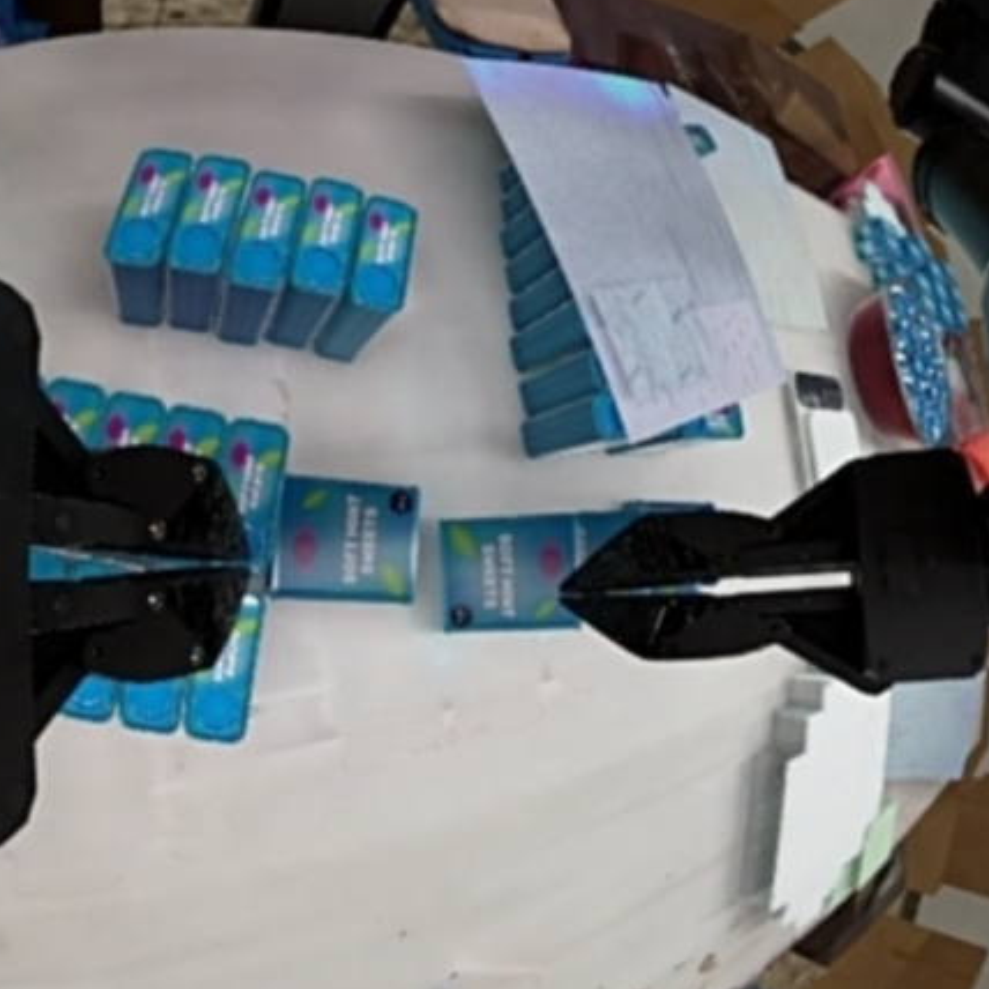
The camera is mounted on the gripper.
Q: For alignment with the holographic sheet at (564, 151), would you move the gripper left or right?
(A) left
(B) right
A: (B)
Q: For alignment with the point at (564, 202), would you move the gripper left or right?
(A) left
(B) right
A: (B)
Q: For alignment with the point at (597, 541), would you move the gripper left or right?
(A) left
(B) right
A: (B)
Q: How far are you from the point at (317, 234)? Measure from the fingertips.
(A) 410 millimetres
(B) 229 millimetres
(C) 128 millimetres
(D) 733 millimetres
A: (B)
Q: how far in front of the tool tip is the holographic sheet at (564, 151), along the approach
(A) 203 millimetres
(B) 1124 millimetres
(C) 636 millimetres
(D) 360 millimetres
A: (A)
Q: For the gripper to line up with the holographic sheet at (564, 151), what vertical move in the gripper's frame is needed?
(A) down by 330 millimetres
(B) up by 330 millimetres
A: (B)
